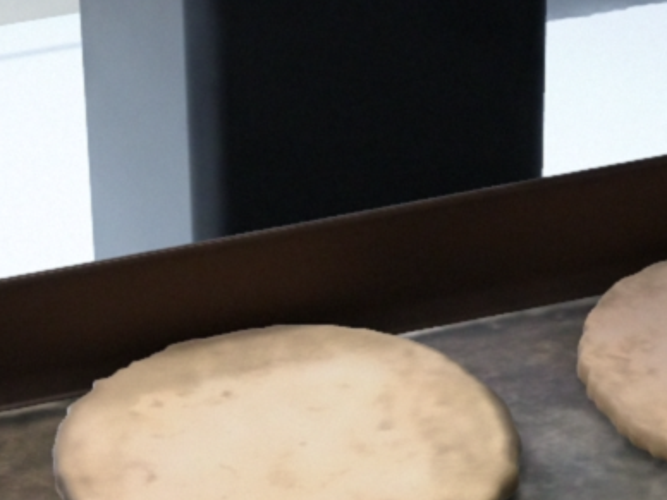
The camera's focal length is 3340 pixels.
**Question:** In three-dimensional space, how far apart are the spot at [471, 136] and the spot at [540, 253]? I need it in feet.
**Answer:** roughly 1.3 ft

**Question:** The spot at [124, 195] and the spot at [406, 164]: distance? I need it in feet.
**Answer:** My estimate is 0.5 ft.

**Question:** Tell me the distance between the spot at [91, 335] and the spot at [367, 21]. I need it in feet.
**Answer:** Best guess: 1.3 ft.

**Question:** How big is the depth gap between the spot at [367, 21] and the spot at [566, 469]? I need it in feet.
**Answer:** Estimated 1.4 ft.

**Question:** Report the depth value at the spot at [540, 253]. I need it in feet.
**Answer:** Roughly 3.1 ft from the viewpoint.

